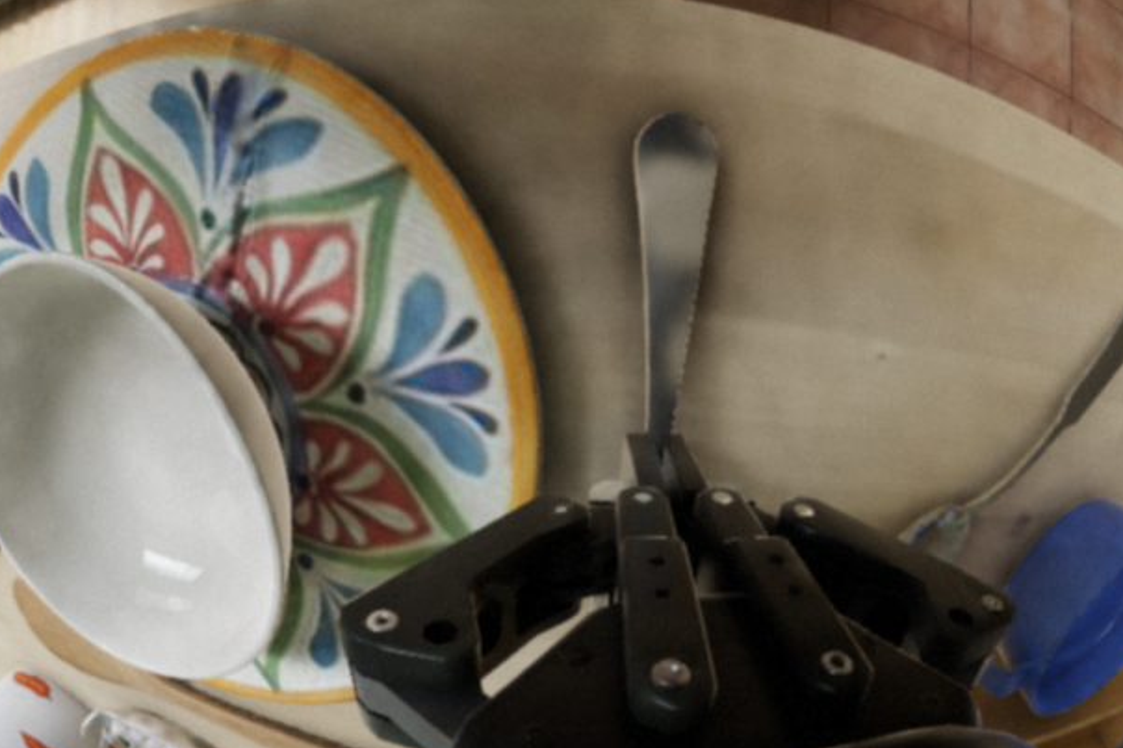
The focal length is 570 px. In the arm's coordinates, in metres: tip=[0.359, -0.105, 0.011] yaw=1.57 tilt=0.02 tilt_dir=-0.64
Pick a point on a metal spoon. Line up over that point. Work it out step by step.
Metal spoon: at (951, 533)
Going straight down, the gripper lands at: (644, 445)
Offset right in the picture ≈ 0.134 m
Offset up in the picture ≈ -0.032 m
Picture right, in the arm's axes = (cos(yaw), sin(yaw)) = (cos(1.57), sin(1.57)) = (0.001, 1.000)
Picture up, in the arm's axes = (-sin(yaw), cos(yaw)) = (-1.000, 0.001)
Move = offset right · picture right + offset up · picture up = 0.134 · (0.001, 1.000) + (-0.032) · (-1.000, 0.001) = (0.032, 0.134) m
New position = tip + move = (0.359, -0.105) + (0.032, 0.134) = (0.391, 0.029) m
Length of the move = √(0.032² + 0.134²) = 0.138 m
Lined up to begin with (within 0.02 m)? 0.138 ≥ 0.02, so no
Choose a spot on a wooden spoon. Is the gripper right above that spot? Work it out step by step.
Wooden spoon: at (36, 613)
Going straight down, the gripper lands at: (644, 445)
Offset right in the picture ≈ -0.331 m
Offset up in the picture ≈ -0.136 m
Picture right, in the arm's axes = (cos(yaw), sin(yaw)) = (cos(1.57), sin(1.57)) = (0.001, 1.000)
Picture up, in the arm's axes = (-sin(yaw), cos(yaw)) = (-1.000, 0.001)
Move = offset right · picture right + offset up · picture up = -0.331 · (0.001, 1.000) + (-0.136) · (-1.000, 0.001) = (0.136, -0.331) m
New position = tip + move = (0.359, -0.105) + (0.136, -0.331) = (0.495, -0.436) m
Length of the move = √(0.136² + (-0.331)²) = 0.358 m
Lined up (within 0.02 m)? 0.358 ≥ 0.02, so no
